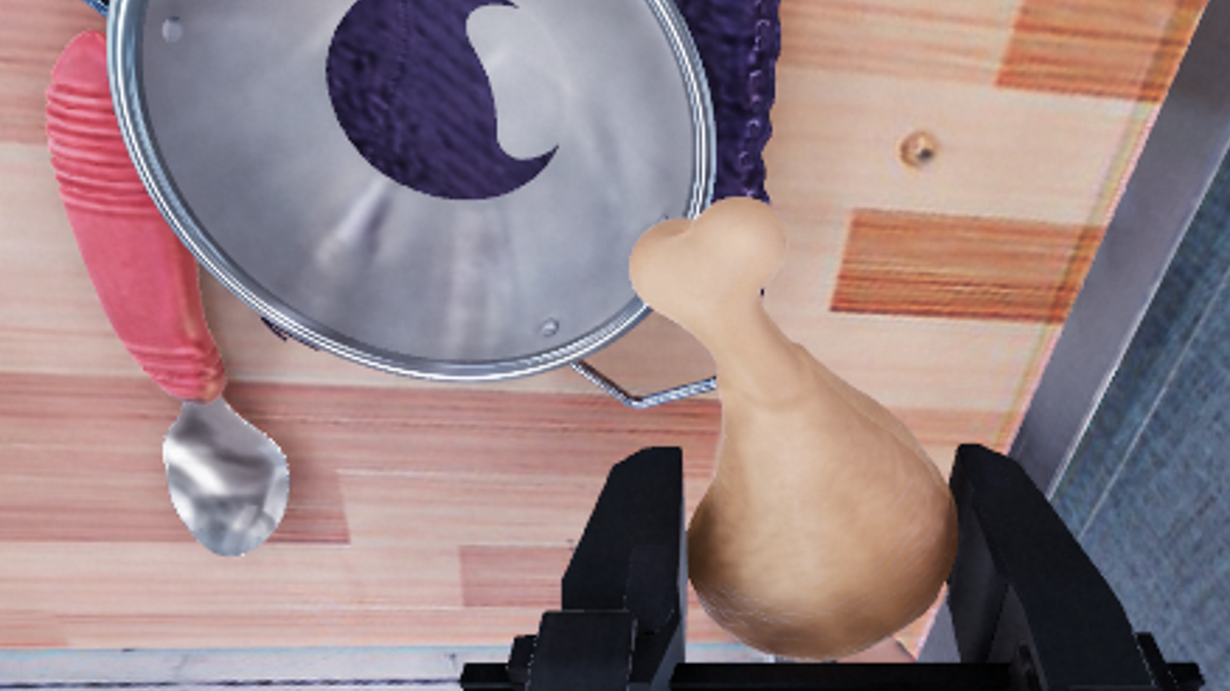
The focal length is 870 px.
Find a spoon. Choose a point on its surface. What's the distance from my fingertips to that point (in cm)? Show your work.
Where the fingertips would meet: pixel (816, 495), depth ≈ 15.1 cm
Spoon: pixel (240, 470), depth ≈ 23.1 cm
Ahead = object depth - fingertip depth = 23.1 - 15.1 = 8.0 cm
Right of the fingertips ≈ -14.6 cm
Down from the fingertips ≈ 0.2 cm
Distance = √(ahead² + right² + down²) = √(8.0² + (-14.6)² + 0.2²) = 16.6 cm
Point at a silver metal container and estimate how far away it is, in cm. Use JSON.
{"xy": [200, 88], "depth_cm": 14.9}
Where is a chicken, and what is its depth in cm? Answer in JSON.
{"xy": [770, 563], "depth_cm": 12.8}
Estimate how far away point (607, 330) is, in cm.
17.2
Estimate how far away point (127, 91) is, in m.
0.134
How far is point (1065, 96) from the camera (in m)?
0.195
